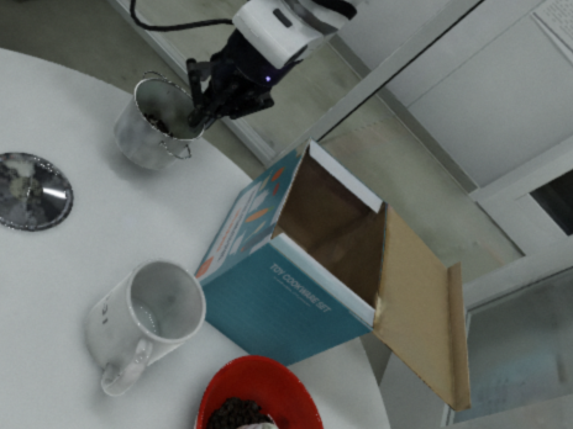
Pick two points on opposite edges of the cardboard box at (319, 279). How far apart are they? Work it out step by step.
Real size ~ 36.8 cm
Edges: (232, 206), (471, 406)
Size in the image = sqrt((471 - 232)**2 + (406 - 206)**2) = 312 px
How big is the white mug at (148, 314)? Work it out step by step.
Real size ~ 12.1 cm
Edges: (93, 359), (194, 277)
Size in the image = sqrt((194 - 93)**2 + (359 - 277)**2) = 130 px
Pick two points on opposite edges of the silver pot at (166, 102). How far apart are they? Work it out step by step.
Real size ~ 11.3 cm
Edges: (138, 163), (182, 88)
Size in the image = sqrt((182 - 138)**2 + (163 - 88)**2) = 87 px
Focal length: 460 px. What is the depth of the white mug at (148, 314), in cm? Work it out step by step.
Distance from the camera = focal length * real size / size in the image = 460 * 12.1 / 130 = 42.8 cm
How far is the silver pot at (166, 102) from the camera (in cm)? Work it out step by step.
Distance from the camera = focal length * real size / size in the image = 460 * 11.3 / 87 = 59.7 cm
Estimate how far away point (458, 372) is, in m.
0.550
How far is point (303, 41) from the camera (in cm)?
43.2
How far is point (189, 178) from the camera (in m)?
0.669
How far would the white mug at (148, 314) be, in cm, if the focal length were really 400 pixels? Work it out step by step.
Distance from the camera = focal length * real size / size in the image = 400 * 12.1 / 130 = 37.2 cm
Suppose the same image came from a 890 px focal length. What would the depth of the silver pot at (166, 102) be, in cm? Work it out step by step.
Distance from the camera = focal length * real size / size in the image = 890 * 11.3 / 87 = 115.6 cm
